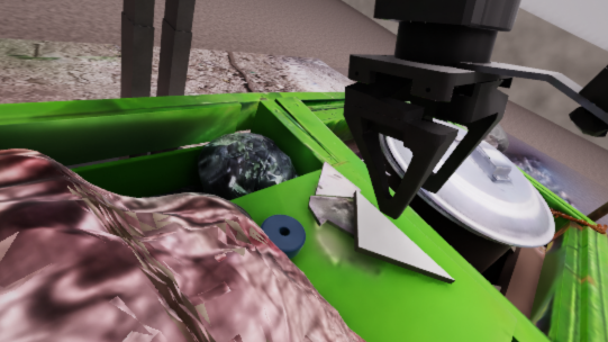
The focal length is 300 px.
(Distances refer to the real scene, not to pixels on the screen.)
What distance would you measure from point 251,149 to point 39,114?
163mm

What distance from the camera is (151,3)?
2.547 ft

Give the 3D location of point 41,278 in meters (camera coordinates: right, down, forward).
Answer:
(-0.074, 0.031, 0.102)

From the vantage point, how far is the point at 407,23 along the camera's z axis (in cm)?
15.7

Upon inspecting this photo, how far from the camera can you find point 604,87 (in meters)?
0.11

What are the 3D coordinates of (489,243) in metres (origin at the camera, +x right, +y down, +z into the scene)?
(0.228, 0.088, 0.336)

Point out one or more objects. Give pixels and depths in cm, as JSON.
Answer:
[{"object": "small white broken tile", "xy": [335, 183], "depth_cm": 27.8}, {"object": "grey flat fragment", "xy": [332, 213], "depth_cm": 24.9}]

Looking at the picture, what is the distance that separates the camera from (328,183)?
0.901ft

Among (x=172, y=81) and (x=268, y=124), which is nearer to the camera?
(x=268, y=124)

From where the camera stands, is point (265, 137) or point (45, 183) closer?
point (45, 183)

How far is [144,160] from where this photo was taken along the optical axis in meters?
0.30

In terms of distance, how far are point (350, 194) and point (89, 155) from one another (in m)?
0.22

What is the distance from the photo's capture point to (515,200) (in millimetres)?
330

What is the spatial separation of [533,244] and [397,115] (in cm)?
28.4

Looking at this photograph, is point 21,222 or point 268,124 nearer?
point 21,222

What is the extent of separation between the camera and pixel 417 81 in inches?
5.34

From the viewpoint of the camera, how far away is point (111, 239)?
0.12 m

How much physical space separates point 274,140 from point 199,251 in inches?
9.22
